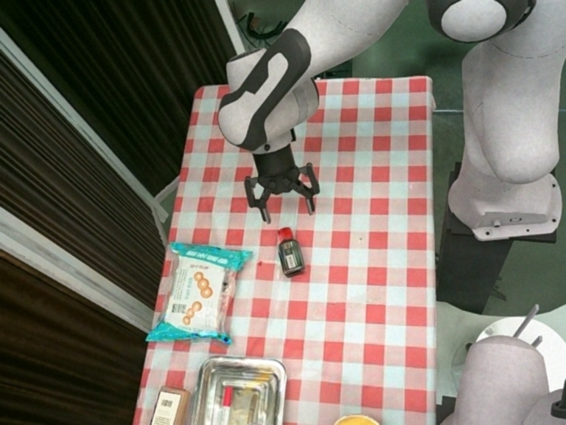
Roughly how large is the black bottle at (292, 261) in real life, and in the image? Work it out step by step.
True size ≈ 8.0 cm
Edge pixels: (286, 239), (296, 275)
Apparent size = √((296 - 286)² + (275 - 239)²) = 37 px
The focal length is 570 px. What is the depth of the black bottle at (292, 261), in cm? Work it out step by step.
Distance from the camera = focal length · true size / apparent size = 570 · 8.0 / 37 = 123.2 cm
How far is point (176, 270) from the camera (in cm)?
125.6
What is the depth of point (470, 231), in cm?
118.3
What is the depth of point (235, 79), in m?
0.986
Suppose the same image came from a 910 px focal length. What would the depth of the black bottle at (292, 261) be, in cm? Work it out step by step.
Distance from the camera = focal length · true size / apparent size = 910 · 8.0 / 37 = 196.8 cm
